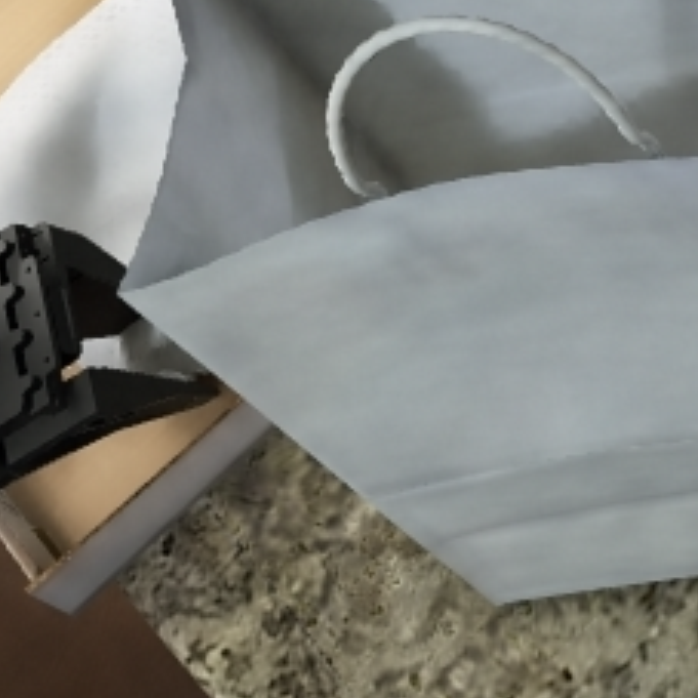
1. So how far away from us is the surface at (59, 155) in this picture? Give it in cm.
Approx. 106.8 cm
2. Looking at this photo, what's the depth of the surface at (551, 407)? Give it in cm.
Approx. 80.0 cm
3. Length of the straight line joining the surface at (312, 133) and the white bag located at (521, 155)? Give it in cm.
Approx. 11.3 cm
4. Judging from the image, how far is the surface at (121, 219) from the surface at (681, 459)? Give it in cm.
Approx. 32.0 cm
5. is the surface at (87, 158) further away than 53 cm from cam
Yep
